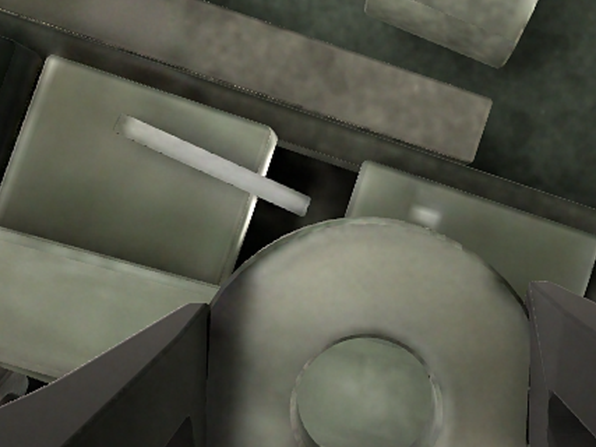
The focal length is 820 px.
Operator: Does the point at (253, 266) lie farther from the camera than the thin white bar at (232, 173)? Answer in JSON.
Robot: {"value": false}
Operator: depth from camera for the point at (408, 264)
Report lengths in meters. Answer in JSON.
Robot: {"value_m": 0.098}
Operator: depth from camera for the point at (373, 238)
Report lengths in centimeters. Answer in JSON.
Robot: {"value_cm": 9.8}
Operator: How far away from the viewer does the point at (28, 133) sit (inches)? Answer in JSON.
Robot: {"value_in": 6.0}
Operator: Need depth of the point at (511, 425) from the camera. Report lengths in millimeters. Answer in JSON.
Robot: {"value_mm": 98}
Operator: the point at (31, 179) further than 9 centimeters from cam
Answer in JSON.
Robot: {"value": true}
